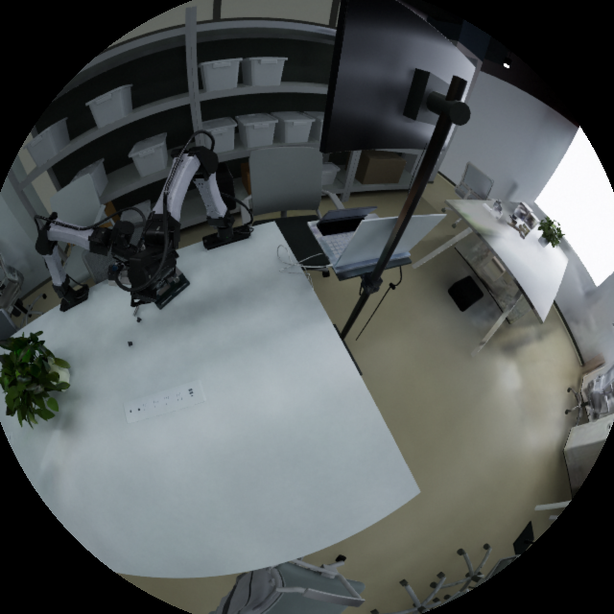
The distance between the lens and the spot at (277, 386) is 61.0 centimeters.
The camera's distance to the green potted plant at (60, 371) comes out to 44.3 centimeters.
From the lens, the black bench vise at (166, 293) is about 70.0 centimeters away.
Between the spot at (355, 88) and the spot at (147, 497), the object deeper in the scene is the spot at (147, 497).
